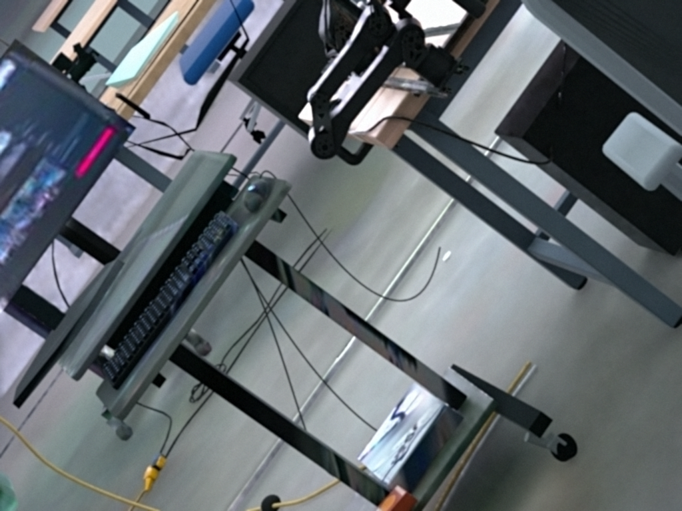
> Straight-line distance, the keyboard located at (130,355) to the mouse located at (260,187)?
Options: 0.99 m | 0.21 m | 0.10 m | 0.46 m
0.46 m
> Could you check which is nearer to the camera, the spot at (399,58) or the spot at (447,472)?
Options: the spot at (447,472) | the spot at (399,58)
the spot at (399,58)
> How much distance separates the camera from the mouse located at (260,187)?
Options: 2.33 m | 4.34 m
4.34 m
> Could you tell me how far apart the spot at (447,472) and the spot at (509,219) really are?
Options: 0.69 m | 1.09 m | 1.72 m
0.69 m
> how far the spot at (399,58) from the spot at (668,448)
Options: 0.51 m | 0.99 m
0.99 m
